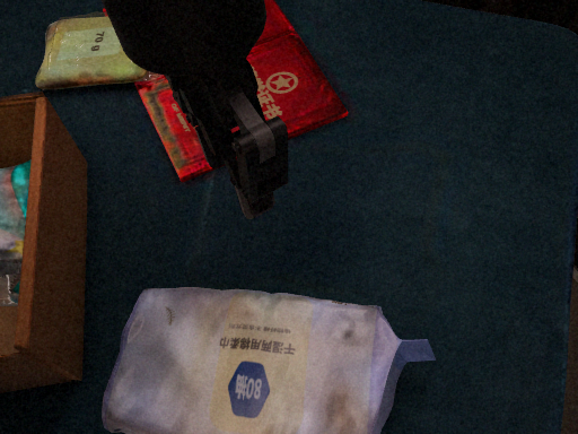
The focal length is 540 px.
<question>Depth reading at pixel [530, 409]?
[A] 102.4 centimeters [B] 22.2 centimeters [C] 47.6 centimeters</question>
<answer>C</answer>
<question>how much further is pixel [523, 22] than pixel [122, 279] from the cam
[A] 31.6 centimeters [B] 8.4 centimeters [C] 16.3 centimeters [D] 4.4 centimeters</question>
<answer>C</answer>
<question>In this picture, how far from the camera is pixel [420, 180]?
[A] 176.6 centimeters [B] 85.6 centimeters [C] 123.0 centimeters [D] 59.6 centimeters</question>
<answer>D</answer>
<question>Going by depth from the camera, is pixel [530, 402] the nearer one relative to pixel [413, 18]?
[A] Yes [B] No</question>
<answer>A</answer>
